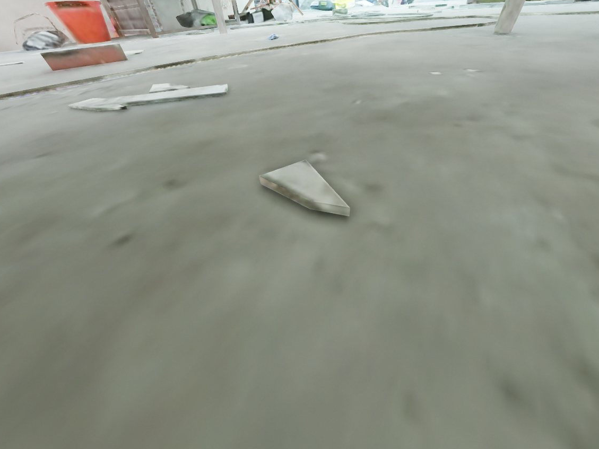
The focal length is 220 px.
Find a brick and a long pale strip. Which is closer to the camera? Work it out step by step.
Brick: at (94, 52), depth ≈ 63.5 cm
Long pale strip: at (179, 94), depth ≈ 33.8 cm
Depths: 33.8 < 63.5
Closer: long pale strip
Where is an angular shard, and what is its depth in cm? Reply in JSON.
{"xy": [290, 177], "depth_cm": 15.1}
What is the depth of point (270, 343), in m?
0.085
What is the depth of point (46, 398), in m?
0.077
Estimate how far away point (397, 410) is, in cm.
6.9
